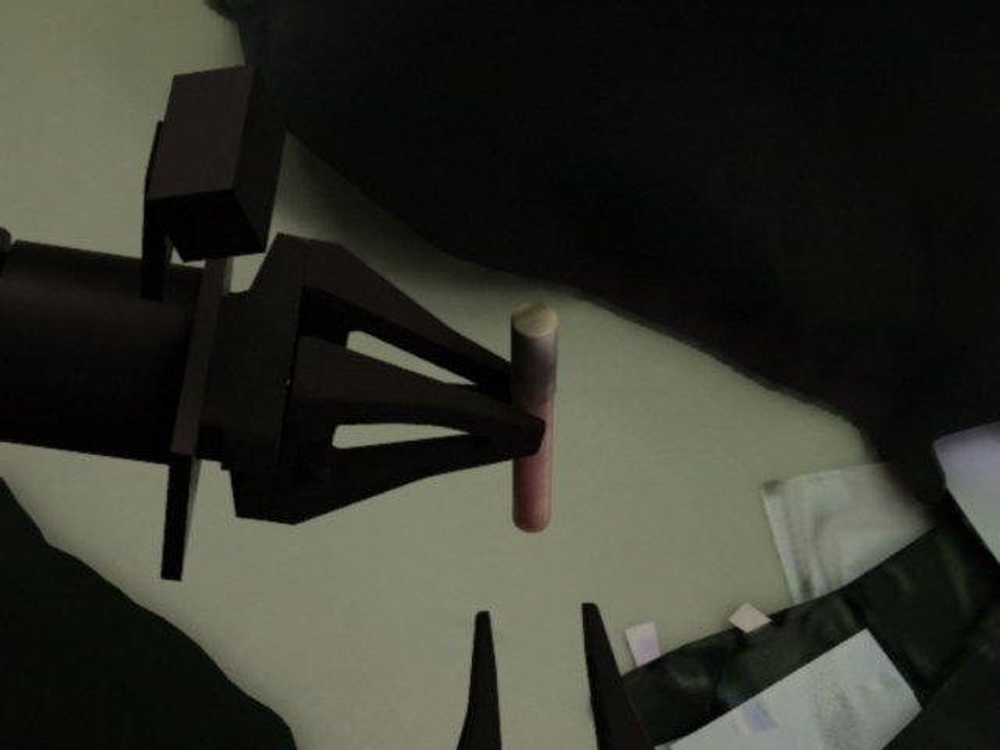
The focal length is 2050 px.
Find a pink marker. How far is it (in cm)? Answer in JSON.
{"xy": [530, 483], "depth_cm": 61.1}
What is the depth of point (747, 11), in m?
0.94
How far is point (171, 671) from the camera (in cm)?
82.6
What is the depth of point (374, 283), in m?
0.58
